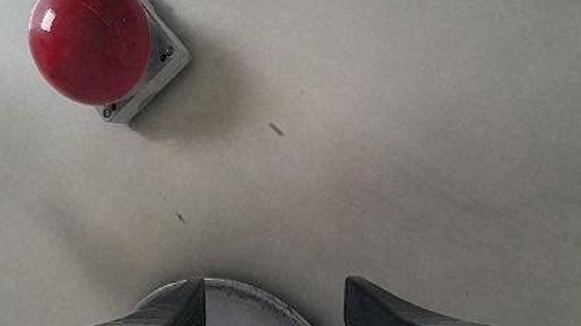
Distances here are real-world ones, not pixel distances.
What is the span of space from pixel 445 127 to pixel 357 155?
0.184 feet

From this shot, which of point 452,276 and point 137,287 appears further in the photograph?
point 137,287

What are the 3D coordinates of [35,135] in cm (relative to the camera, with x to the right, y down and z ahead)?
(-24.2, -2.6, 28.8)

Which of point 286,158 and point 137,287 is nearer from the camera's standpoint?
point 286,158

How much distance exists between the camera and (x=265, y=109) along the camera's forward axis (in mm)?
247

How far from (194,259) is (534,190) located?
0.235 m

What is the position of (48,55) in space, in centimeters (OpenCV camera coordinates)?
(-15.4, -6.8, 19.5)

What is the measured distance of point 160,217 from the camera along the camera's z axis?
0.266 m

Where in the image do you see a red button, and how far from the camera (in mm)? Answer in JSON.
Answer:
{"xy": [120, 53], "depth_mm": 203}

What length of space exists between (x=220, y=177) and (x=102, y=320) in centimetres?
17.8

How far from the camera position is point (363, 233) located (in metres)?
0.237

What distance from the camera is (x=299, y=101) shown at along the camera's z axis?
24.2cm

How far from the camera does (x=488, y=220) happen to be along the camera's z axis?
0.224 m

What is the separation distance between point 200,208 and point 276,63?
0.413ft

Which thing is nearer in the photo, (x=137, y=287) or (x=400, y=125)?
(x=400, y=125)

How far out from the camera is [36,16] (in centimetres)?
19.3

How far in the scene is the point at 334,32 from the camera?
236mm

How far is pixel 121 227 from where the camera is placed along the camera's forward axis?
0.274 meters
